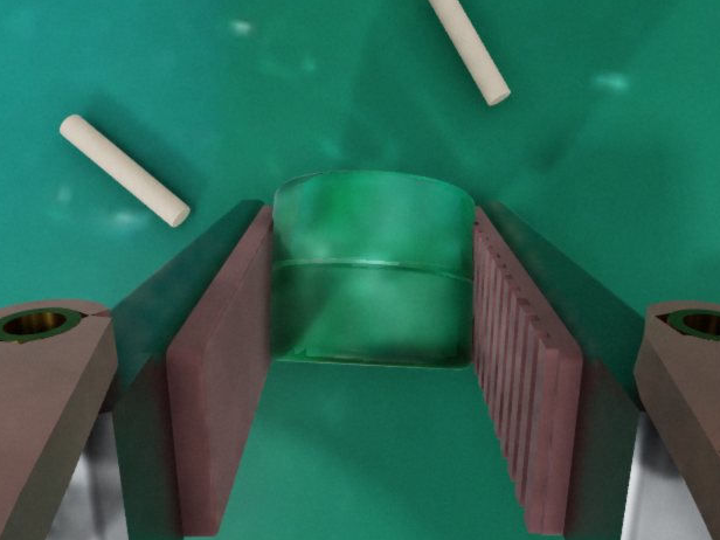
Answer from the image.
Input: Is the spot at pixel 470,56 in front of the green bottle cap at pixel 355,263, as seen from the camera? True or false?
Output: False
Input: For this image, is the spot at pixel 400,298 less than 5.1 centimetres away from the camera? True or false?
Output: False
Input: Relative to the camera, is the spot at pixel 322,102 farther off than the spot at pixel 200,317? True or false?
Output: True
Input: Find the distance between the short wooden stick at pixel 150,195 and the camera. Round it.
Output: 13 centimetres
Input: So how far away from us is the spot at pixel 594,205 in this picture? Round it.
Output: 14 centimetres
